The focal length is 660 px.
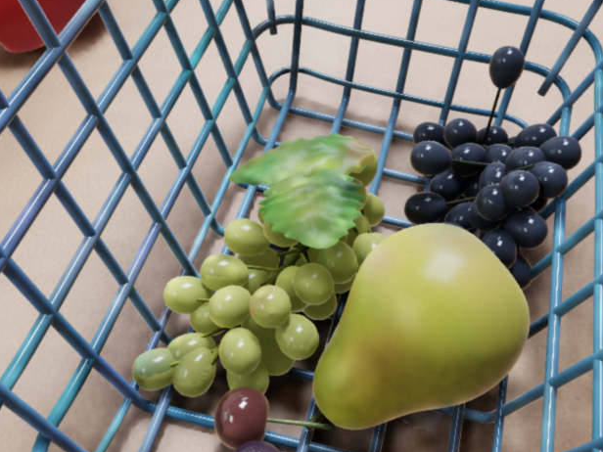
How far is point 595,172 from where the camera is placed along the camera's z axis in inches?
10.17

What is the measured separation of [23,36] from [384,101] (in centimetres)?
20.5

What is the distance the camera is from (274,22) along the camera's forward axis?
0.351 meters

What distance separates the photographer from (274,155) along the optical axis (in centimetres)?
27.6

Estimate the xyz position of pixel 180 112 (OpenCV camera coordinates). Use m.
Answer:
(-0.066, -0.063, 0.369)

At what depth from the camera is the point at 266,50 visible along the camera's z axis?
40.4cm

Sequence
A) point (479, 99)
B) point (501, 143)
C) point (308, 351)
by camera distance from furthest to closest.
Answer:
point (479, 99)
point (501, 143)
point (308, 351)

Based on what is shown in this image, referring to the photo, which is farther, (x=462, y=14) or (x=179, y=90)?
(x=462, y=14)

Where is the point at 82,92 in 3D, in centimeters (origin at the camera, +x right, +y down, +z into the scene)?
(-7.1, -4.4, 22.2)

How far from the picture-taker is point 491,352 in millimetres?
221

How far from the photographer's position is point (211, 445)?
0.845ft

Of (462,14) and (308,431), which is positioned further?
(462,14)

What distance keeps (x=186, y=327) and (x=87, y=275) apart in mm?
53

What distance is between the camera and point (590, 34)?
0.311 m

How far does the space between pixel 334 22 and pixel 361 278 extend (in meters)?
0.235

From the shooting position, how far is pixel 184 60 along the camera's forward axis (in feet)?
0.924

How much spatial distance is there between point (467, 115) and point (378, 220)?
4.22 inches
